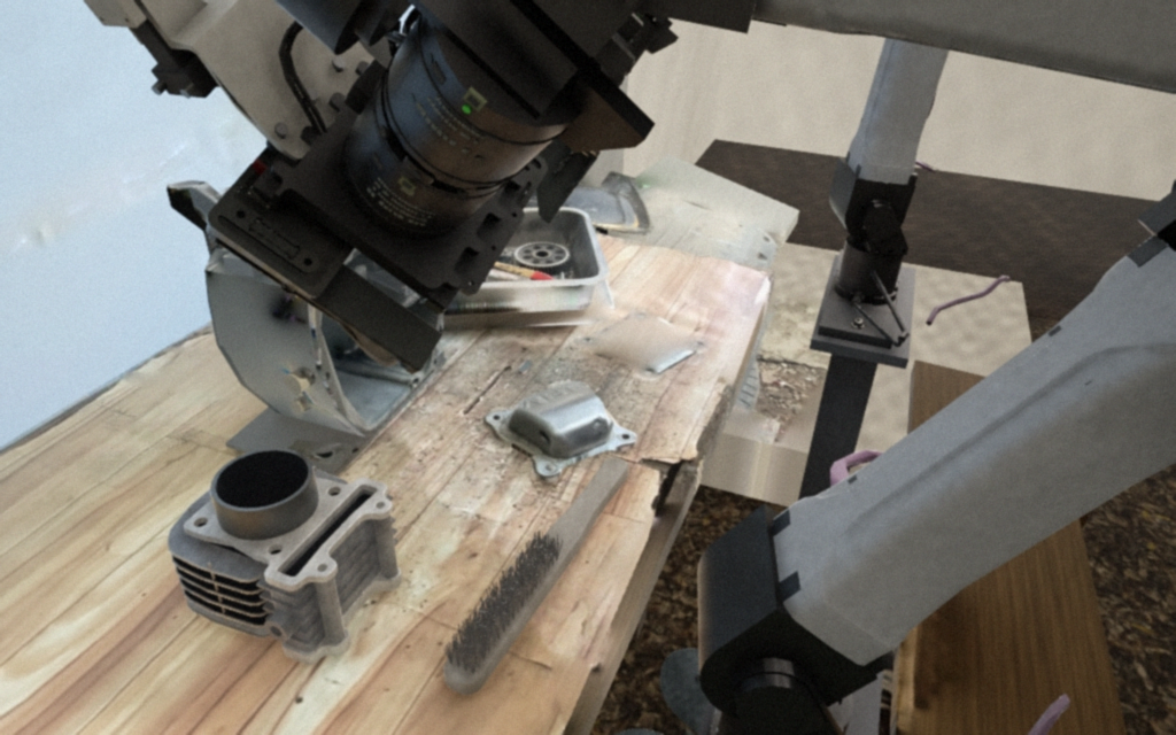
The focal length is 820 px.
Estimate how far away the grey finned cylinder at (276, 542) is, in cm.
52.5
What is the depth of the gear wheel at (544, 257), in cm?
102.8
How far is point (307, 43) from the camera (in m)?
0.32
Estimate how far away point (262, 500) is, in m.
0.54
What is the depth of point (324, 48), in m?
0.33
